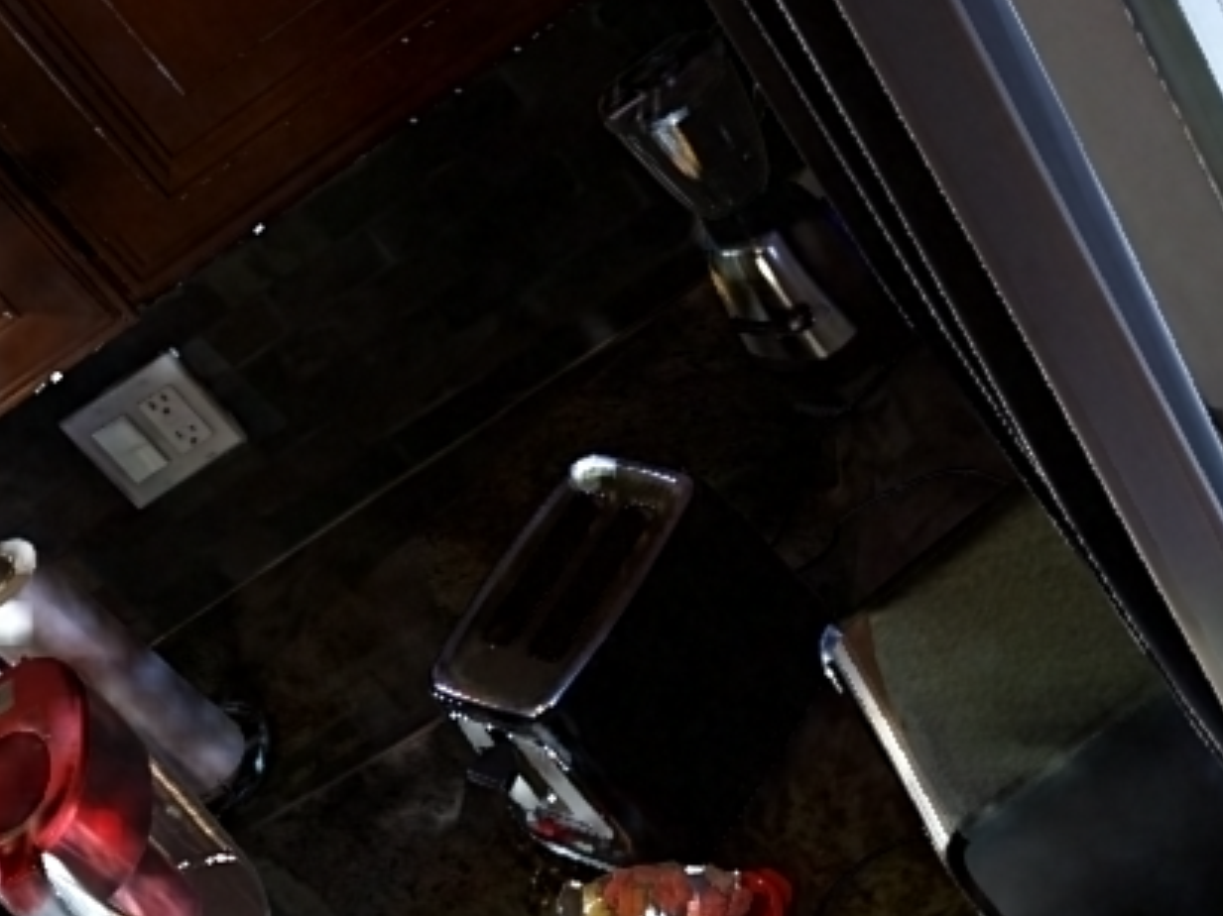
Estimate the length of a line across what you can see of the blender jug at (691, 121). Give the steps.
Physical size ≈ 14.4 cm
Endpoints: (646, 48), (744, 207)
Size in the image = √((744 − 646)² + (207 − 48)²) = 187 px
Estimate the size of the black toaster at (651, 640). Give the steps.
Physical size ≈ 28.6 cm
Endpoints: (519, 826), (742, 514)
Size in the image = √((742 − 519)² + (826 − 514)²) = 384 px
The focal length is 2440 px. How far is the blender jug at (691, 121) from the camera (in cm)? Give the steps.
Depth = focal length × physical size ÷ size in the image = 2440 × 14.4 ÷ 187 = 187.9 cm
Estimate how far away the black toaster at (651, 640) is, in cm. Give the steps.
Depth = focal length × physical size ÷ size in the image = 2440 × 28.6 ÷ 384 = 181.7 cm
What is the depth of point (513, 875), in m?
1.807
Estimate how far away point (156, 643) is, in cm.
224.8
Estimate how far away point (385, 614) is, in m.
2.088
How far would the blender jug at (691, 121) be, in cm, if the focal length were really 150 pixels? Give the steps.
Depth = focal length × physical size ÷ size in the image = 150 × 14.4 ÷ 187 = 11.6 cm
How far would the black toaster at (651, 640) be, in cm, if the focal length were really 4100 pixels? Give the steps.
Depth = focal length × physical size ÷ size in the image = 4100 × 28.6 ÷ 384 = 305.4 cm
